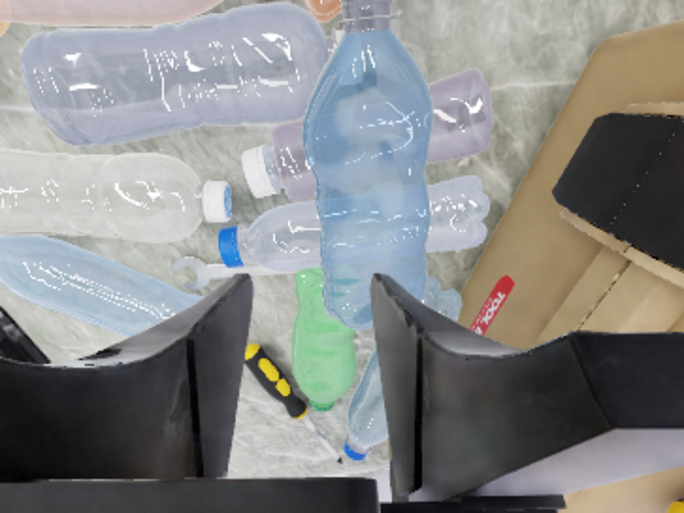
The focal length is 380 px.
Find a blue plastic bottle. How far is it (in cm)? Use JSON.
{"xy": [375, 104], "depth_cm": 20.6}
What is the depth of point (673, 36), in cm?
20.0
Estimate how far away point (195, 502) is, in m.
0.030
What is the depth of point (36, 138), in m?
0.298
